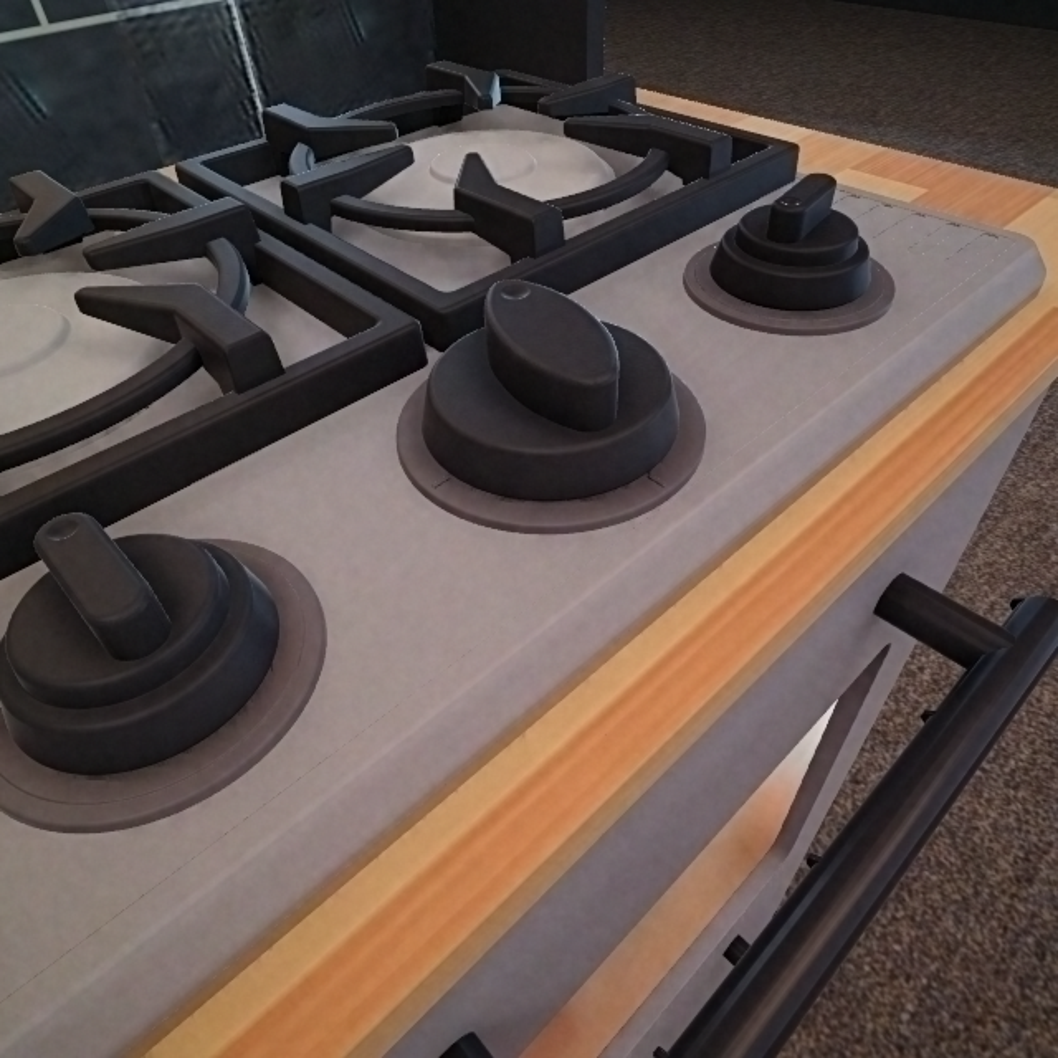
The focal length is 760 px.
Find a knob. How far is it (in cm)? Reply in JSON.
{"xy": [513, 417], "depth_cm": 12.8}
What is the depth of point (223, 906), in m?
0.087
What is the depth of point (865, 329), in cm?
16.6
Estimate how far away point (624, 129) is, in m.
0.213
